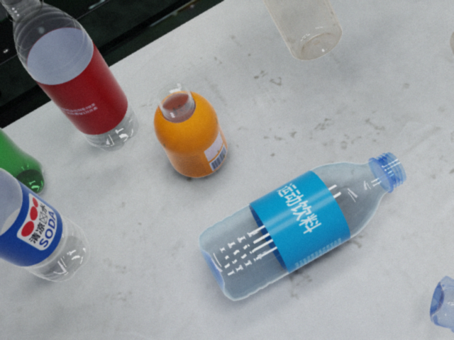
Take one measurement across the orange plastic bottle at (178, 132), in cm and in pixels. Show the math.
Physical size ≈ 6.2 cm
Edges: (159, 143), (216, 114)
Apparent size = √((216 - 159)² + (143 - 114)²) = 64 px
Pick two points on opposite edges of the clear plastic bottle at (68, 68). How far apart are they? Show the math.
Physical size ≈ 6.3 cm
Edges: (41, 88), (97, 48)
Apparent size = √((97 - 41)² + (88 - 48)²) = 69 px
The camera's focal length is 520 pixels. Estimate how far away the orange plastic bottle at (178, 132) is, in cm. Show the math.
Distance = focal length × physical size / apparent size = 520 × 6.2 / 64 = 50.4 cm
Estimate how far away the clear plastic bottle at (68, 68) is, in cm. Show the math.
Distance = focal length × physical size / apparent size = 520 × 6.3 / 69 = 47.5 cm
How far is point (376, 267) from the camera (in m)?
0.49
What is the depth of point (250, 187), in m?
0.55
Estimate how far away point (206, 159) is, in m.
0.53
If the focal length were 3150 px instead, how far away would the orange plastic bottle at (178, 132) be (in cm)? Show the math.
Distance = focal length × physical size / apparent size = 3150 × 6.2 / 64 = 305.2 cm
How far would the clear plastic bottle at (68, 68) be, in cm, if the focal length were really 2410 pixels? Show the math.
Distance = focal length × physical size / apparent size = 2410 × 6.3 / 69 = 220.0 cm
